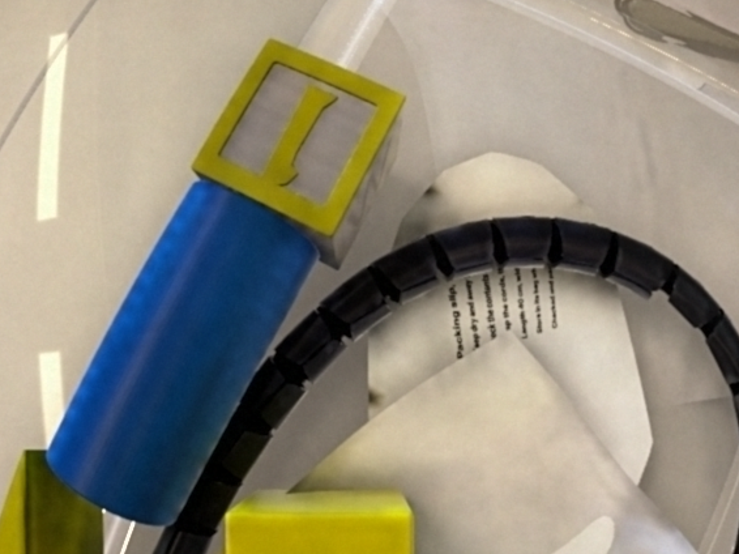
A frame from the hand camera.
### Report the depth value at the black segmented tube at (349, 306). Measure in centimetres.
11.5

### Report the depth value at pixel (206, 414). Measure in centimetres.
9.8

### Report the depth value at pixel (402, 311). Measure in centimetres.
12.6

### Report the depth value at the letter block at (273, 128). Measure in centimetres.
10.4

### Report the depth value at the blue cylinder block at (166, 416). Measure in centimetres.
9.4

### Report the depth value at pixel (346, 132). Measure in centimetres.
10.4

